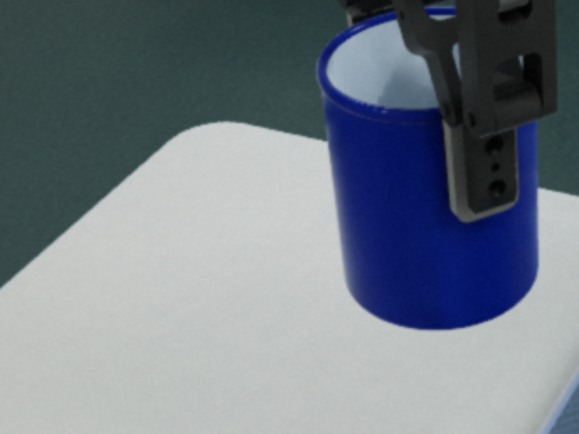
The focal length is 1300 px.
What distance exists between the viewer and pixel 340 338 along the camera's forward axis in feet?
2.33

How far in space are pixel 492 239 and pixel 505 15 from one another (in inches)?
3.96

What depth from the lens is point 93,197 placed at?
2.27m

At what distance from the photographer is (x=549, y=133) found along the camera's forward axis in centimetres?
225.8

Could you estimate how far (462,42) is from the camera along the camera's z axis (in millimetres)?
358

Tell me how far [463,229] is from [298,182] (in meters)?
0.42

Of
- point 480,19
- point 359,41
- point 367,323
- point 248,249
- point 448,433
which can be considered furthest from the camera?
point 248,249

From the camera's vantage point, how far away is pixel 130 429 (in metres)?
0.67

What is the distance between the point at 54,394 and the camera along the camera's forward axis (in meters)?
0.70

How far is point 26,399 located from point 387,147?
362 mm

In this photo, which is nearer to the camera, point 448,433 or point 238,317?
point 448,433

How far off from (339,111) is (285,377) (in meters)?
0.30

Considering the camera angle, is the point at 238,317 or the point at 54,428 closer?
the point at 54,428

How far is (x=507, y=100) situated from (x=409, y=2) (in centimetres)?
4.1

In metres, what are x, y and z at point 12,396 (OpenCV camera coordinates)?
(-0.150, 0.097, 0.708)

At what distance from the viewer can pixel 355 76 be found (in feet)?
1.50

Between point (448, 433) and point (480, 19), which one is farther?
point (448, 433)

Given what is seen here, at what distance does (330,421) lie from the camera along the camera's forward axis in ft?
2.16

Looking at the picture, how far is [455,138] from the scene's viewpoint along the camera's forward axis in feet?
1.29

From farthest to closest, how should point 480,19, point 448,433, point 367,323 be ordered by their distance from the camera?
point 367,323 > point 448,433 > point 480,19

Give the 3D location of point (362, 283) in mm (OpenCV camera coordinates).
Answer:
(26, 23, 455)

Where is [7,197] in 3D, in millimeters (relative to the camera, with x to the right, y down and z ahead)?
(-495, -33, 2310)

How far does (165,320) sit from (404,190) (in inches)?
13.80
